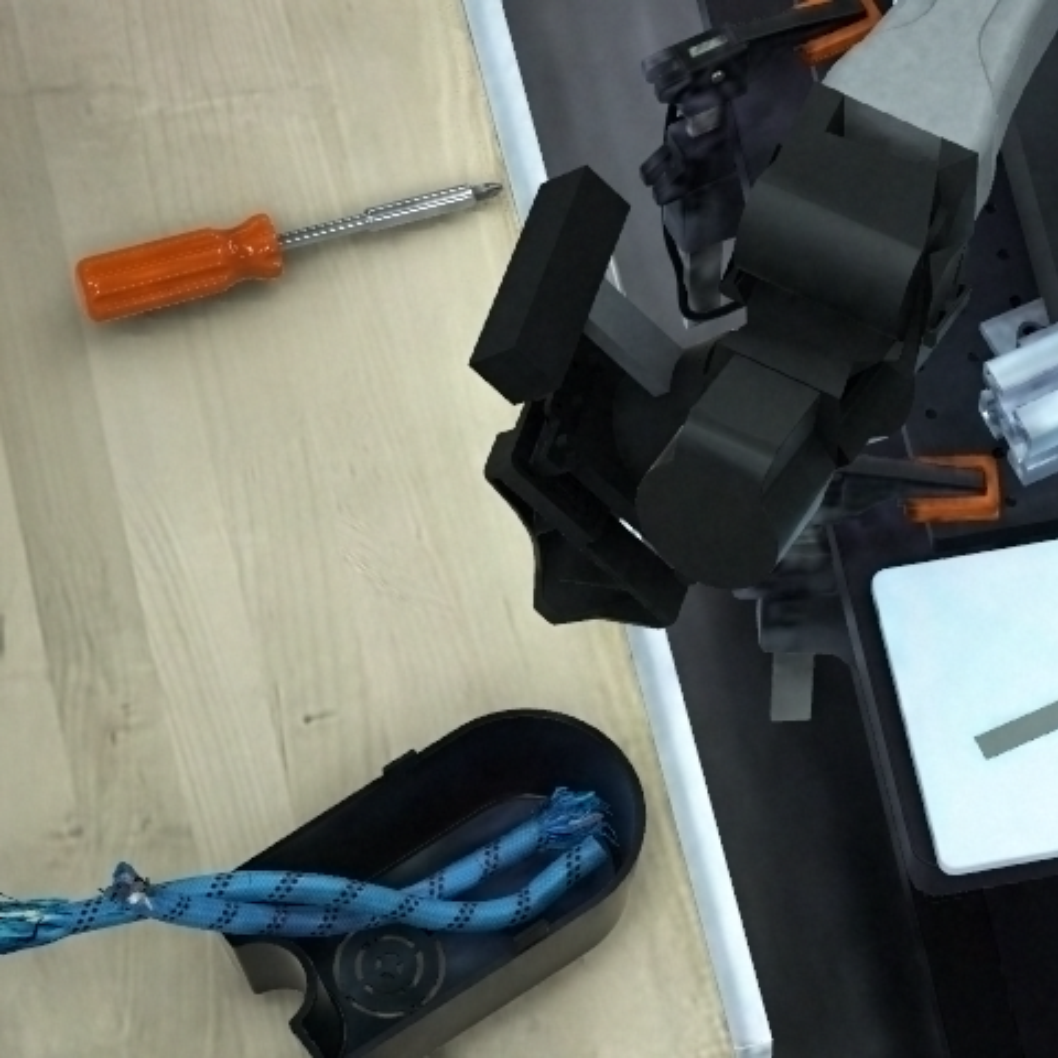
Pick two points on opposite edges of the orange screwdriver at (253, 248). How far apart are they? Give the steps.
Physical size ≈ 19.2 cm
Endpoints: (77, 293), (502, 187)
Size in the image = sqrt((502 - 77)^2 + (293 - 187)^2) = 438 px
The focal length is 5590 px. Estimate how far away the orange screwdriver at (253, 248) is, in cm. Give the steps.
Depth = focal length * physical size / size in the image = 5590 * 19.2 / 438 = 245.0 cm
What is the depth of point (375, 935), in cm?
225.0
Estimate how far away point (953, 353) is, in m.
2.53
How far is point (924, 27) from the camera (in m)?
2.02
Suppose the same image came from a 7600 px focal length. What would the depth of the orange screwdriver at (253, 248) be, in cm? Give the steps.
Depth = focal length * physical size / size in the image = 7600 * 19.2 / 438 = 333.2 cm
